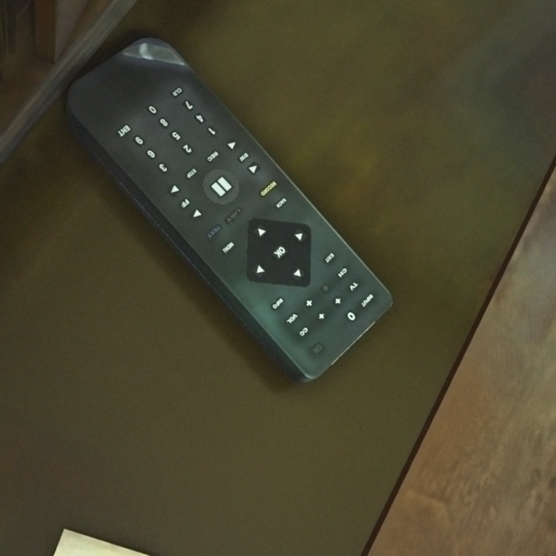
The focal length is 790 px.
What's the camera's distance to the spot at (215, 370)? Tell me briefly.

About 342 mm from the camera.

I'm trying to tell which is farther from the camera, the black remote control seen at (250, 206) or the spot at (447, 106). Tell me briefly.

The spot at (447, 106) is further.

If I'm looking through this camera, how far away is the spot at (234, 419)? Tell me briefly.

339 mm from the camera.

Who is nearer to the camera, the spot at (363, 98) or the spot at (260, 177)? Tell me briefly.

I'd say the spot at (260, 177).

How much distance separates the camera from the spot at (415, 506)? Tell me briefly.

Close to 355 mm.

